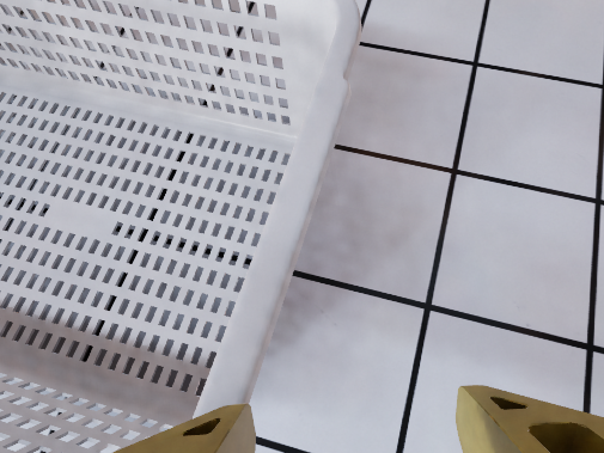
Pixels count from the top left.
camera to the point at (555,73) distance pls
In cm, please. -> Around 26.4 centimetres
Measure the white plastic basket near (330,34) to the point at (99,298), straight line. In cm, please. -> Around 21.8 centimetres
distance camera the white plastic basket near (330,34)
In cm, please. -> Around 18.5 centimetres
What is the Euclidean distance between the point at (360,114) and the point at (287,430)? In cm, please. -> Around 22.4 centimetres
